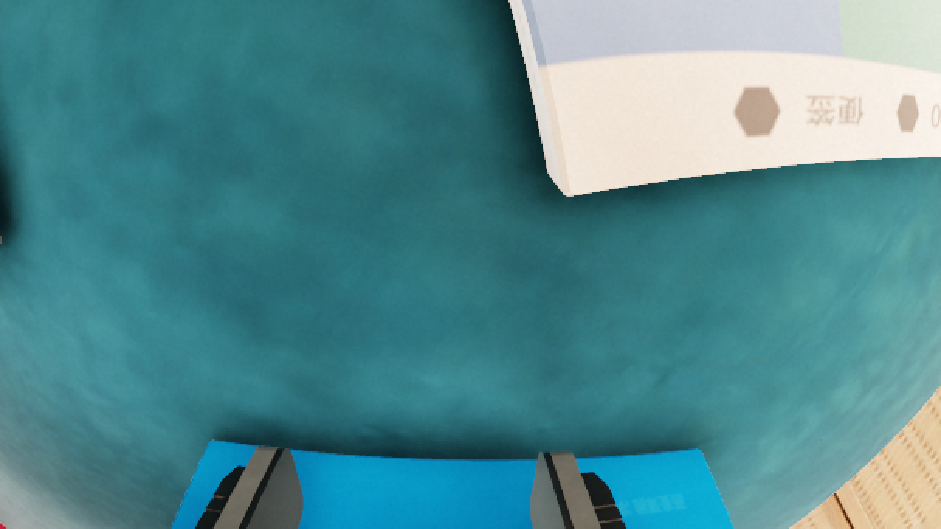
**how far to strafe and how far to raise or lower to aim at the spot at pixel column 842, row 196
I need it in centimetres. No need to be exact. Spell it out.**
Eleven centimetres right, seven centimetres up

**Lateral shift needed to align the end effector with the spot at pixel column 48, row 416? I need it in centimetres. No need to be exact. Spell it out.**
Seventeen centimetres left

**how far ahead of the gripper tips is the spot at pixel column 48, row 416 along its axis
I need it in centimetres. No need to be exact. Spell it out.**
Three centimetres

